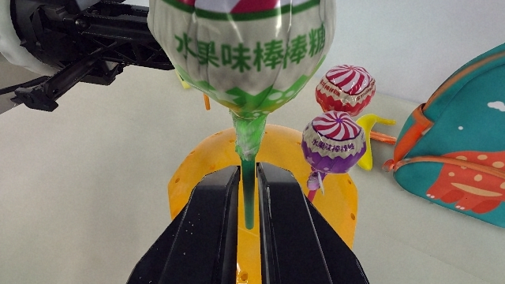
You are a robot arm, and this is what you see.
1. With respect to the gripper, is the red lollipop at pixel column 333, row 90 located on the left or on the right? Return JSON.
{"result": "right"}
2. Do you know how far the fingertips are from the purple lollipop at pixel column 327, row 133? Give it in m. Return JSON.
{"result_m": 0.035}
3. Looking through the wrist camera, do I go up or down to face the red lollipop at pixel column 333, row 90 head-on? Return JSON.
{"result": "up"}
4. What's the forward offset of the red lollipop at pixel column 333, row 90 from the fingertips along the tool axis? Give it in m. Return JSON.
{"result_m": 0.043}
